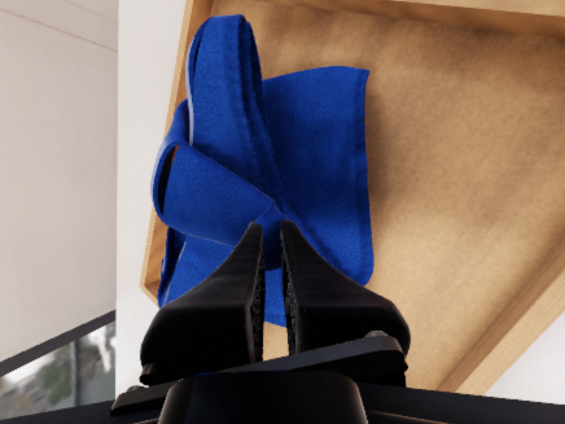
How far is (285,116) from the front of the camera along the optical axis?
0.15 m

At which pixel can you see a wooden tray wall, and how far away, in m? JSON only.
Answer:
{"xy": [499, 341], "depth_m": 0.116}

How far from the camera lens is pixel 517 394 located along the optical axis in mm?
136

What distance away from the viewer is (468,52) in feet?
0.38

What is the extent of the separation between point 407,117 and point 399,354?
12.7 cm

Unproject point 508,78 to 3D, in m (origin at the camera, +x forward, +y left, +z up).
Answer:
(0.111, -0.099, 0.059)

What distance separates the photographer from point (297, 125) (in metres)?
0.15

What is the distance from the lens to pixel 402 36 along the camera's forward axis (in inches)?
5.00

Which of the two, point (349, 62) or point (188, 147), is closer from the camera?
point (188, 147)

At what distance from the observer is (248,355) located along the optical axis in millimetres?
52

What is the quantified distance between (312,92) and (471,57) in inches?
2.89

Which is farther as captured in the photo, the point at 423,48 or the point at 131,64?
the point at 131,64

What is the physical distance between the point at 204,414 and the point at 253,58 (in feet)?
0.42

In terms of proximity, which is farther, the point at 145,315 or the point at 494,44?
the point at 145,315

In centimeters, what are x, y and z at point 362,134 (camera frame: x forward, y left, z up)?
(12.7, -4.0, 4.0)

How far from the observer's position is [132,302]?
0.34m

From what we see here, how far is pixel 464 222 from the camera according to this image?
0.13 meters

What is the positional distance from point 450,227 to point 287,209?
0.09 meters
